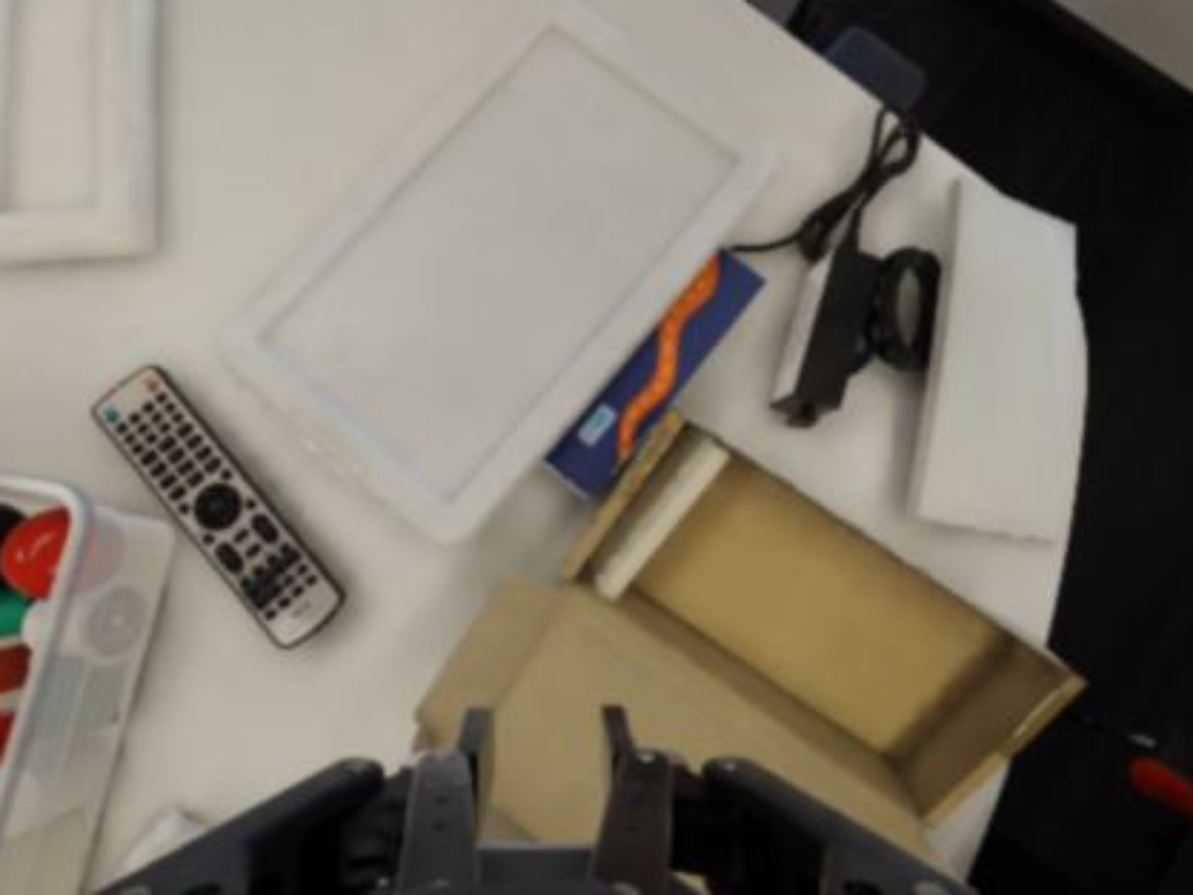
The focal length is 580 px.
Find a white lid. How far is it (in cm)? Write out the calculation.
Location: (542, 167)
Endpoints: (323, 462), (663, 66)
Size in pixels = sqrt((663 - 323)**2 + (462 - 66)**2) = 522 px
Physical size ~ 33.3 cm
Distance from the camera = focal length * physical size / size in pixels = 580 * 33.3 / 522 = 37.0 cm
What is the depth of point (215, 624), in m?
0.380
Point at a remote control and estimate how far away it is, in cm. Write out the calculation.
Location: (190, 470)
Endpoints: (123, 381), (320, 628)
Size in pixels = sqrt((320 - 123)**2 + (628 - 381)**2) = 316 px
Physical size ~ 20.5 cm
Distance from the camera = focal length * physical size / size in pixels = 580 * 20.5 / 316 = 37.6 cm
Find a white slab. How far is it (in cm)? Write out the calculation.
Location: (994, 393)
Endpoints: (981, 531), (1024, 206)
Size in pixels = sqrt((1024 - 981)**2 + (531 - 206)**2) = 328 px
Physical size ~ 23.3 cm
Distance from the camera = focal length * physical size / size in pixels = 580 * 23.3 / 328 = 41.2 cm
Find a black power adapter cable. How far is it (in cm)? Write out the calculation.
Location: (888, 344)
Endpoints: (890, 366), (921, 252)
Size in pixels = sqrt((921 - 890)**2 + (366 - 252)**2) = 118 px
Physical size ~ 7.8 cm
Distance from the camera = focal length * physical size / size in pixels = 580 * 7.8 / 118 = 38.3 cm
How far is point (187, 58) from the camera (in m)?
0.434
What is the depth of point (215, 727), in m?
0.371
